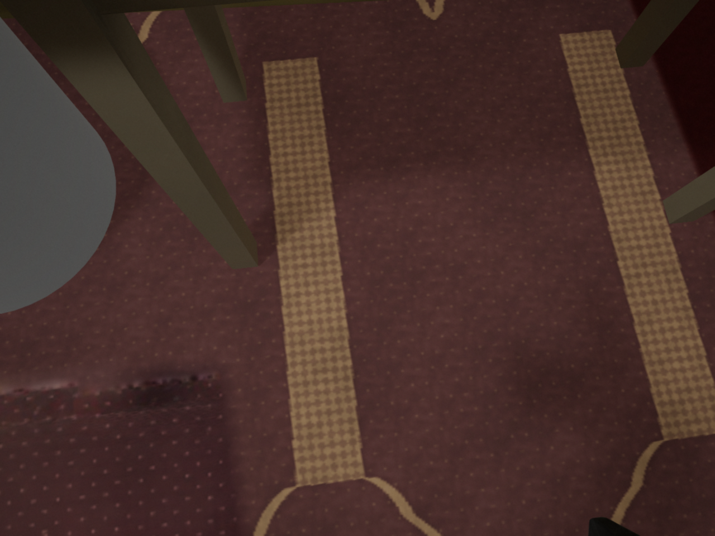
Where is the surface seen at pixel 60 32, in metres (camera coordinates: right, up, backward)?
(-0.188, 0.149, -0.325)

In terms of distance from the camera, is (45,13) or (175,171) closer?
(45,13)

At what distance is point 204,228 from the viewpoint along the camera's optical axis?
677 millimetres

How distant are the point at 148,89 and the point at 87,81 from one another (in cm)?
4.7

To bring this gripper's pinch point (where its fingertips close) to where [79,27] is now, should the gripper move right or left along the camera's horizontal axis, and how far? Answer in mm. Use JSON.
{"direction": "left", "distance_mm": 176}

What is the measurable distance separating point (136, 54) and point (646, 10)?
2.912ft

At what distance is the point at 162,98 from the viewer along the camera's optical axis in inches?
17.33

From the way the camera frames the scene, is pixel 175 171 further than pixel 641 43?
No

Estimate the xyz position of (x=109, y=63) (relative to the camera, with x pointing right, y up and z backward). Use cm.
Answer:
(-17.3, 14.2, -35.7)

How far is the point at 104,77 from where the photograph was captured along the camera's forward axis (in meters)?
0.371

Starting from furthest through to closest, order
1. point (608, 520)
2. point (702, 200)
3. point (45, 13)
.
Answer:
point (702, 200)
point (45, 13)
point (608, 520)

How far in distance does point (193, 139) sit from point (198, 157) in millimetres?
20

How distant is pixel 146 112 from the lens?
417 mm

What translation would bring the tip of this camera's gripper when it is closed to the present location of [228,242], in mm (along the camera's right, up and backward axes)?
(-187, 96, -641)

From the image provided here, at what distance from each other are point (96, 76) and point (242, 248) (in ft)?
1.376

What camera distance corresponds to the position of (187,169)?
517mm

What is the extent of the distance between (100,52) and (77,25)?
26 mm

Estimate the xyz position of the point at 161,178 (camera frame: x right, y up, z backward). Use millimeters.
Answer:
(-202, 92, -530)

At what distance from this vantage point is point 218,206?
2.014 feet

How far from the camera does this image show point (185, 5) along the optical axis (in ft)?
1.085

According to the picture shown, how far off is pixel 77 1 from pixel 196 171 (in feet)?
0.762

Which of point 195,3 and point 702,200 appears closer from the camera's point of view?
point 195,3

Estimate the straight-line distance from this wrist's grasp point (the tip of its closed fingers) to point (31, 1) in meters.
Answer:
0.350

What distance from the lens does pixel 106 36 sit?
1.099 ft

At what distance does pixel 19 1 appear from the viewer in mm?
299

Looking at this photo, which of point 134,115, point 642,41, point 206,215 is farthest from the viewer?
point 642,41
